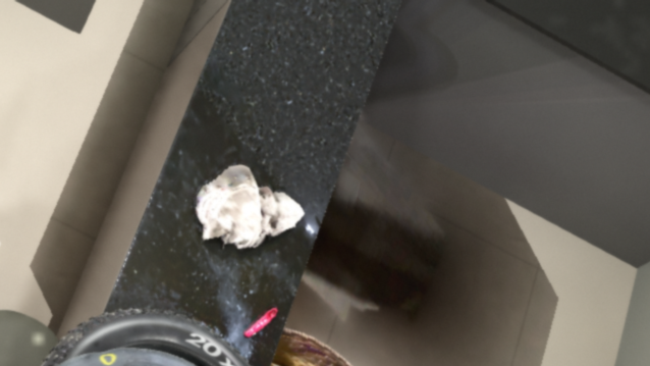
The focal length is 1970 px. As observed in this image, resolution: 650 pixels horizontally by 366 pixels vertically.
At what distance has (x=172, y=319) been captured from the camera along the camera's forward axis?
14.005ft

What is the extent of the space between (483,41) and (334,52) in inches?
32.50

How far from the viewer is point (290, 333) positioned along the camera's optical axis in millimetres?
4623

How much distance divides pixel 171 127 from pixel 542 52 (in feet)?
3.47

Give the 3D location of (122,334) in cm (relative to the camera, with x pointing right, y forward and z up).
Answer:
(-43.2, 420.5, -32.5)

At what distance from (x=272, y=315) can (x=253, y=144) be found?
1.384ft

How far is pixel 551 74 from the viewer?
5.56 m

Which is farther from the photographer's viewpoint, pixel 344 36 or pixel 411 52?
pixel 411 52

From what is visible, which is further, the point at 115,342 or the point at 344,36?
the point at 344,36

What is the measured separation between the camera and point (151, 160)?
17.505 ft

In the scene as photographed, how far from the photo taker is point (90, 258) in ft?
17.97

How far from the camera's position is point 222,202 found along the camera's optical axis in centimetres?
449.1

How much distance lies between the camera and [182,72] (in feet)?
18.18

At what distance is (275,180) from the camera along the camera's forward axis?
461.9 cm

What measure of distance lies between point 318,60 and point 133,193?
81.3 cm

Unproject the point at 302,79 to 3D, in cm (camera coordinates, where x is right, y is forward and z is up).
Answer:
(-5.5, 474.9, 25.1)

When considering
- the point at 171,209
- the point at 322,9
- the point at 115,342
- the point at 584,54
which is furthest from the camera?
the point at 584,54

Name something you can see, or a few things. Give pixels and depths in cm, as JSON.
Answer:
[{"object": "white rag", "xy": [244, 210], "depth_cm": 449.1}]
